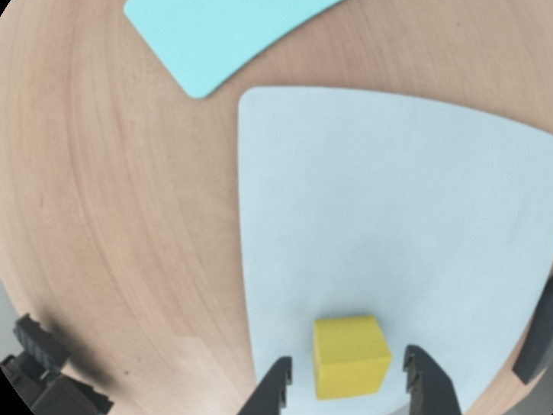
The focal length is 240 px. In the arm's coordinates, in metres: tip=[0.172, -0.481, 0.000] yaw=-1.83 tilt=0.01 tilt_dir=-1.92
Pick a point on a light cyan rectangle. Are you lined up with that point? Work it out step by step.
Light cyan rectangle: at (216, 33)
Going straight down, the gripper lands at: (330, 339)
Error right in the picture ≈ -0.042 m
Error up in the picture ≈ 0.118 m
Picture right, in the arm's axes = (cos(yaw), sin(yaw)) = (cos(-1.83), sin(-1.83)) = (-0.256, -0.967)
Picture up, in the arm's axes = (-sin(yaw), cos(yaw)) = (0.967, -0.256)
Move = error right × picture right + error up × picture up = -0.042 × (-0.256, -0.967) + 0.118 × (0.967, -0.256) = (0.125, 0.010) m
Goal = tip + move = (0.172, -0.481) + (0.125, 0.010) = (0.297, -0.471) m
Length of the move = √(0.125² + 0.010²) = 0.125 m
Lined up (within 0.02 m)? 0.125 ≥ 0.02, so no
